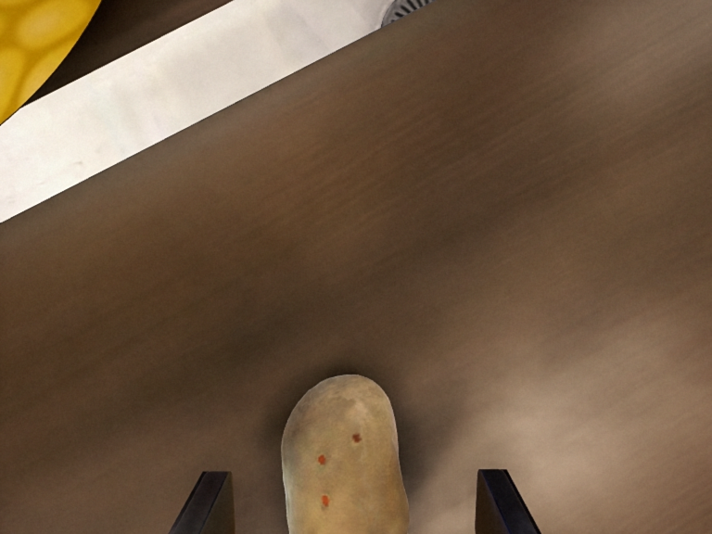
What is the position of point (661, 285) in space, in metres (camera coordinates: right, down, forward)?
(0.107, 0.006, 0.165)

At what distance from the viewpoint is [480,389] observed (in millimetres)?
163

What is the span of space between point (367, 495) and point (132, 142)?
953 millimetres

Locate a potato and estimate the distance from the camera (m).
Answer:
(321, 457), 0.132 m

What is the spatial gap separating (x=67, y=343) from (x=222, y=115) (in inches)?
3.93

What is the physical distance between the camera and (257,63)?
93.3 centimetres

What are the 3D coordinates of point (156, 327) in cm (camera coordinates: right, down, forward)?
(-7.1, 2.2, 16.9)

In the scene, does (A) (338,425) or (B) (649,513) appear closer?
(A) (338,425)

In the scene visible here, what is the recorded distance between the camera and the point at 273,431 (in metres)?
0.164

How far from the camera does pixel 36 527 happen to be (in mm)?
162

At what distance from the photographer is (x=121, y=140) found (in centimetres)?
92.1

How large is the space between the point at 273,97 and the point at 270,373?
0.101 meters

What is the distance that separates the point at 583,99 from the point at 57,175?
0.998 m

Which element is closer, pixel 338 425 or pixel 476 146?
pixel 338 425

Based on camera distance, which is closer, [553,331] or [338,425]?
[338,425]

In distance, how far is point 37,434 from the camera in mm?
166

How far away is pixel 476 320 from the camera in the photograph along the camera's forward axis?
0.544 feet

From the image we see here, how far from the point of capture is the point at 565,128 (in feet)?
0.567
